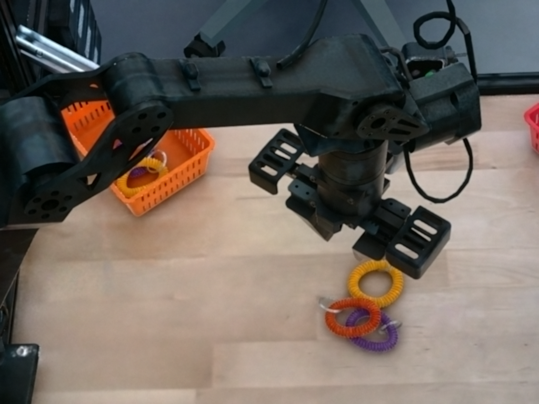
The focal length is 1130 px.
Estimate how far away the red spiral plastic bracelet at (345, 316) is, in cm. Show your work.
Physical span ≈ 5.4 cm
Opposite edges: (324, 316), (380, 317)
Span in the image = √((380 − 324)² + (317 − 316)²) = 56 px
Depth = focal length × physical span / span in the image = 1130 × 5.4 / 56 = 109.0 cm
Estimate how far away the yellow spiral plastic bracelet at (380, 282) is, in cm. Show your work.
Physical span ≈ 5.1 cm
Opposite edges: (352, 272), (401, 291)
Span in the image = √((401 − 352)² + (291 − 272)²) = 53 px
Depth = focal length × physical span / span in the image = 1130 × 5.1 / 53 = 108.7 cm
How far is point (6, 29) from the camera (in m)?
1.111
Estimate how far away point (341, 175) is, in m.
0.921
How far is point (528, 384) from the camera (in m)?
1.052
